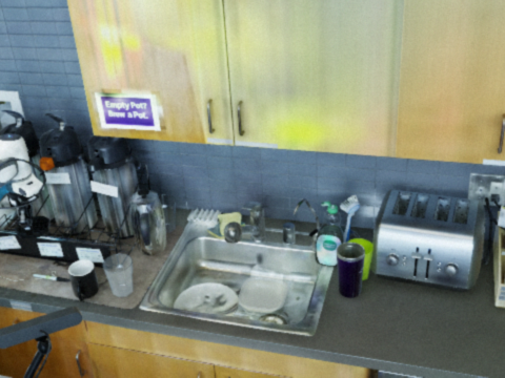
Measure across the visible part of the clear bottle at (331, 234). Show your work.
True size ≈ 8.1 cm
Edges: (317, 232), (343, 236)
Apparent size = √((343 - 317)² + (236 - 232)²) = 26 px
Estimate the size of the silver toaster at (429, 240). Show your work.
True size ≈ 31.3 cm
Edges: (373, 234), (483, 247)
Apparent size = √((483 - 373)² + (247 - 234)²) = 111 px
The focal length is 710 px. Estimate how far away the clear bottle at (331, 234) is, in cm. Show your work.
Depth = focal length · true size / apparent size = 710 · 8.1 / 26 = 221.2 cm
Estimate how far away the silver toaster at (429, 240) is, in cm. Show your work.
Depth = focal length · true size / apparent size = 710 · 31.3 / 111 = 200.2 cm
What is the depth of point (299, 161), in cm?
240.5
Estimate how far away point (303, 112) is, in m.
1.96
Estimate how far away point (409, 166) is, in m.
2.29
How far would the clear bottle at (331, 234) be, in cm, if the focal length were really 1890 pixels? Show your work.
Depth = focal length · true size / apparent size = 1890 · 8.1 / 26 = 588.8 cm
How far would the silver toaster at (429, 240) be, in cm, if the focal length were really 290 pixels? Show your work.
Depth = focal length · true size / apparent size = 290 · 31.3 / 111 = 81.8 cm
